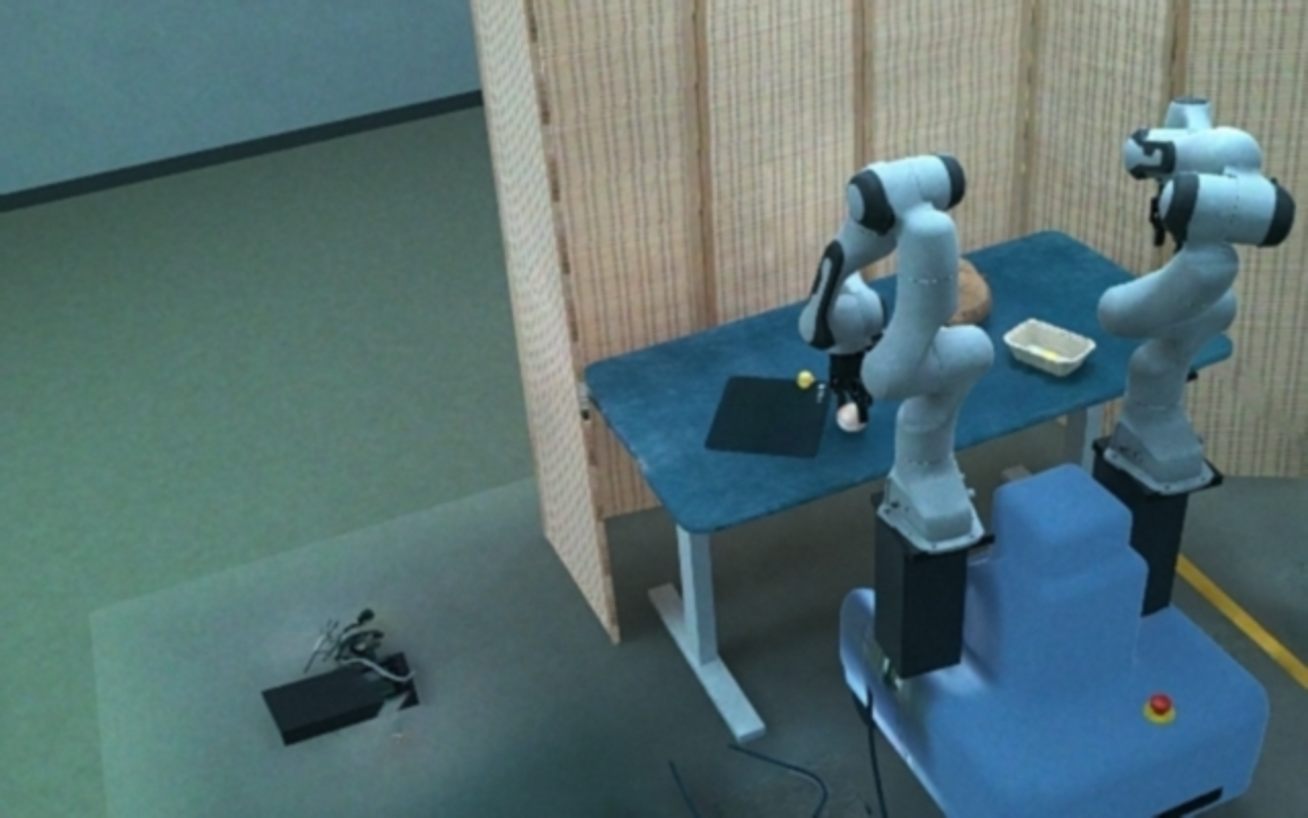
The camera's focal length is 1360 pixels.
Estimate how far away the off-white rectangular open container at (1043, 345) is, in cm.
308.2
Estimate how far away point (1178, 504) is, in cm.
283.1
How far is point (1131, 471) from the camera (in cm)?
274.5
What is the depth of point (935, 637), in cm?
284.1
